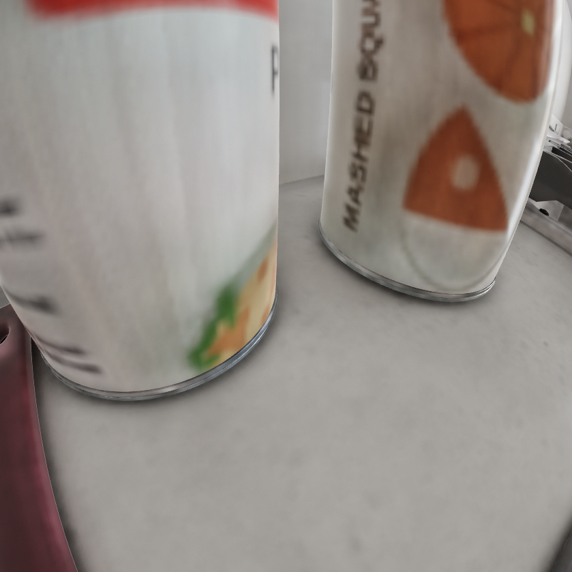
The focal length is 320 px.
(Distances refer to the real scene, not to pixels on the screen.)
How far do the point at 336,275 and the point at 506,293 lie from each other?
0.219ft

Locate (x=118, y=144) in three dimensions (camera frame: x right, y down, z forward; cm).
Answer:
(-1.9, -1.7, 3.2)

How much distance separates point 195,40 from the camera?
0.03 m

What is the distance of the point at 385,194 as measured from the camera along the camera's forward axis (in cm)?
8.2

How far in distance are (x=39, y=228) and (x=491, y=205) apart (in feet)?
0.32

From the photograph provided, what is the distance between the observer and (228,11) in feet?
0.10

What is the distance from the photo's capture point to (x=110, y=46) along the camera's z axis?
2.5 cm

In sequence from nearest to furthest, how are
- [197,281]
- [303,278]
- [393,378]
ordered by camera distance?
[197,281], [393,378], [303,278]

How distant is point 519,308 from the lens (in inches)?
3.75

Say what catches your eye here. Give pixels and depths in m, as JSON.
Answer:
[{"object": "white label can", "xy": [428, 228], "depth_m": 0.080}]

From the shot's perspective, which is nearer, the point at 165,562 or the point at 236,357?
the point at 165,562

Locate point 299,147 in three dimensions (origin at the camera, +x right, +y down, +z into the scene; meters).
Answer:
(0.008, -0.066, 0.145)

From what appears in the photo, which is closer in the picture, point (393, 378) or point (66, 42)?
point (66, 42)

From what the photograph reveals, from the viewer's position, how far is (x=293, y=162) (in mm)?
148

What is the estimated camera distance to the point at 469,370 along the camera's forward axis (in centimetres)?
7.4

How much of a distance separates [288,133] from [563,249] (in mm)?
168

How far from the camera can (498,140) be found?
0.202 ft

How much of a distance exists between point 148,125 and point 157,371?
0.04 meters
